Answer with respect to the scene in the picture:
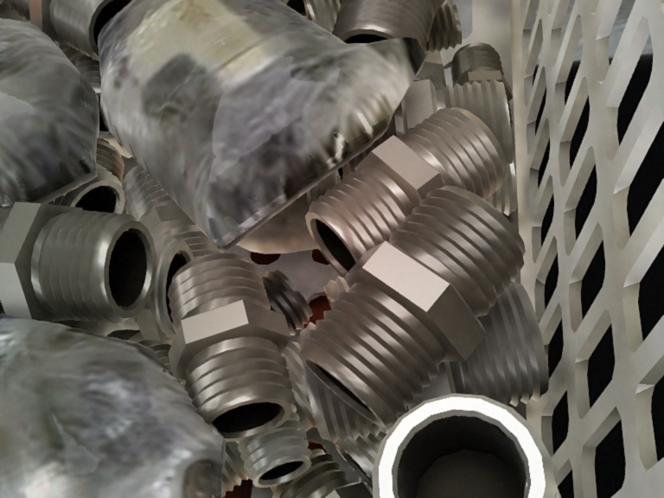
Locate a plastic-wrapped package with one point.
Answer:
(245, 86)

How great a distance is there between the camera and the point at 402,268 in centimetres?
13.0

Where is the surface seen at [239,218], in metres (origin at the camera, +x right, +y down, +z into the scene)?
(-0.018, -0.006, 0.156)

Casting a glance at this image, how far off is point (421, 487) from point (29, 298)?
82mm

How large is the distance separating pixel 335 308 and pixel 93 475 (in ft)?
0.149

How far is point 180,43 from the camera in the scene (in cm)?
16.7

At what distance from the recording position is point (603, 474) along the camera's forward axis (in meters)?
0.259

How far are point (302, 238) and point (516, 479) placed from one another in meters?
0.106

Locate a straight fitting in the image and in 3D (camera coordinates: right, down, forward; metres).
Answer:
(85, 278), at (-0.044, 0.005, 0.146)

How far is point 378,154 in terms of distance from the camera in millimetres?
156

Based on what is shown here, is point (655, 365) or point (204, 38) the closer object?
point (655, 365)

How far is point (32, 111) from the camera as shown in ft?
0.551

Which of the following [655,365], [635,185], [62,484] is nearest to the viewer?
[655,365]

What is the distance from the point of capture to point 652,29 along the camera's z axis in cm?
11.3

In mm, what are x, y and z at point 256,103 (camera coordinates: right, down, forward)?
(-14, -28, 157)

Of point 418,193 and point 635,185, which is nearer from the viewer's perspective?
point 418,193

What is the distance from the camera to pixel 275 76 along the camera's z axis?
15.8 centimetres

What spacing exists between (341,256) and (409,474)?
67mm

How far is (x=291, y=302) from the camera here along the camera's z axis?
7.67 inches
